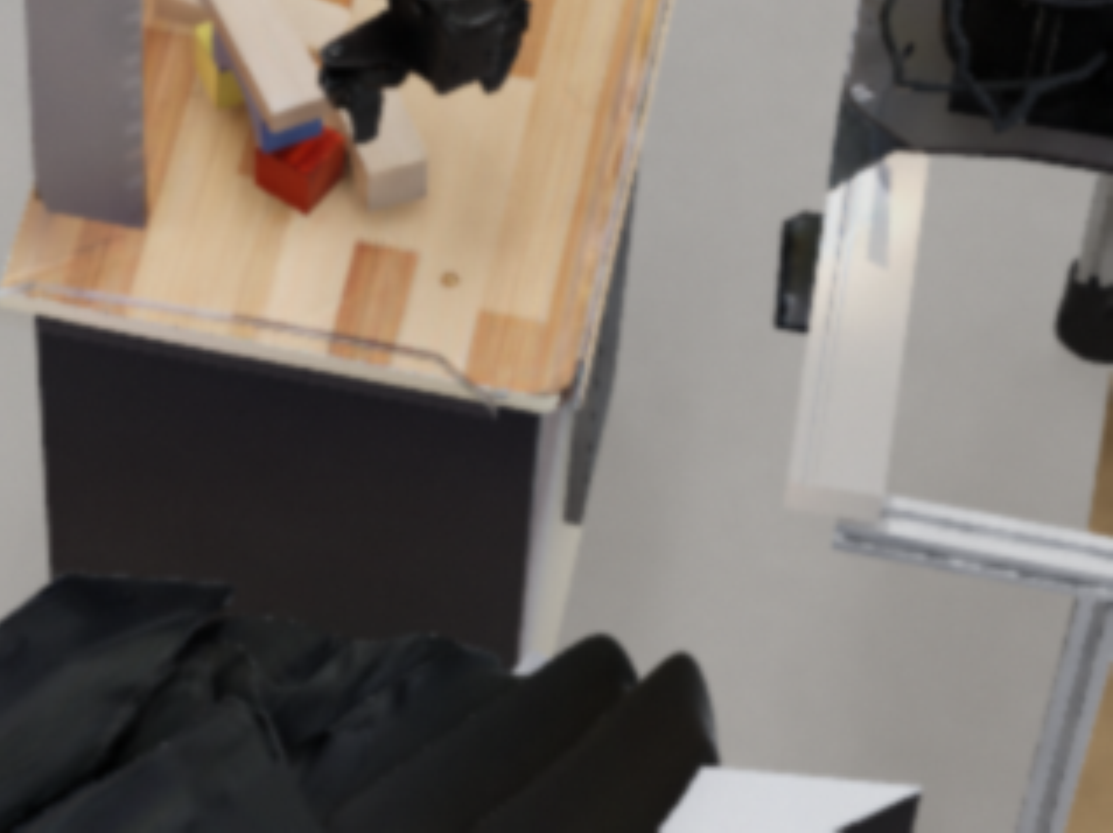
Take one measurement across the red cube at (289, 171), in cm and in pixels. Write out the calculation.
Real size ≈ 3.8 cm
Edge pixels: (256, 171), (342, 171)
Apparent size = 342 − 256 = 86 px
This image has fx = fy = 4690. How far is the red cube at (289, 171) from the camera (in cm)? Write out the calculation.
Distance from the camera = focal length × real size ÷ apparent size = 4690 × 3.8 ÷ 86 = 207.2 cm
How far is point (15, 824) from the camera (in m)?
1.91
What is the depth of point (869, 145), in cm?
205.7
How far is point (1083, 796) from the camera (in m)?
2.33
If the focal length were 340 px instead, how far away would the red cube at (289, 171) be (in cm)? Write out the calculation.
Distance from the camera = focal length × real size ÷ apparent size = 340 × 3.8 ÷ 86 = 15.0 cm
